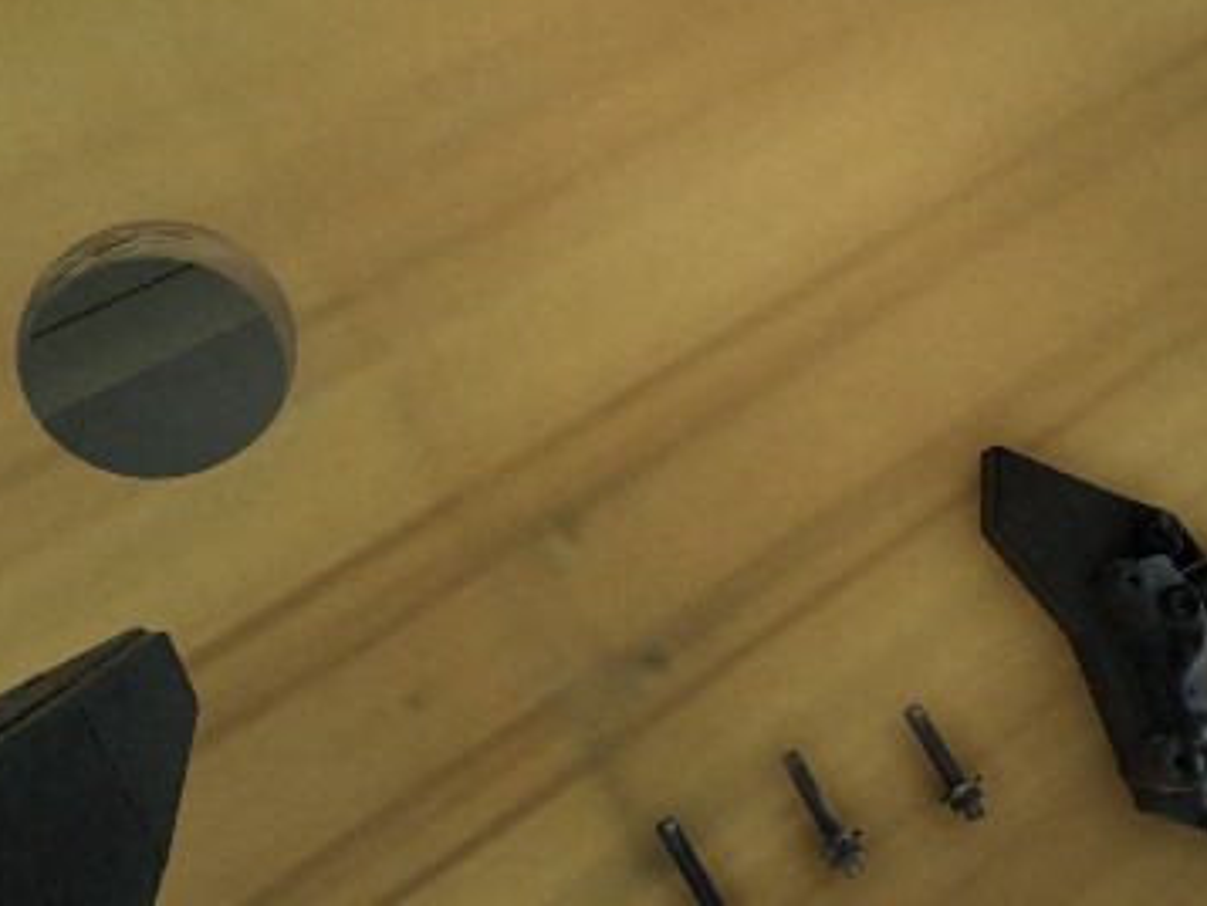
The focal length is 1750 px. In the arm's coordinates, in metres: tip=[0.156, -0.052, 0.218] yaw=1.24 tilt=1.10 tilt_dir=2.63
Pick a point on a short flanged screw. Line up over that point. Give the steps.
Short flanged screw: pixel (681, 843)
Spot straight below the gripper: (359, 740)
Gap right in the picture ≈ 0.062 m
Gap up in the picture ≈ -0.020 m
Picture right, in the arm's axes = (cos(yaw), sin(yaw)) = (cos(1.24), sin(1.24)) = (0.325, 0.946)
Picture up, in the arm's axes = (-sin(yaw), cos(yaw)) = (-0.946, 0.325)
Move = gap right * picture right + gap up * picture up = 0.062 * (0.325, 0.946) + (-0.020) * (-0.946, 0.325) = (0.039, 0.052) m
New position = tip + move = (0.156, -0.052) + (0.039, 0.052) = (0.195, 0.000) m
Distance to move = sqrt(0.039^2 + 0.052^2) = 0.065 m
Lined up to begin with (within 0.02 m)? 0.065 >= 0.02, so no
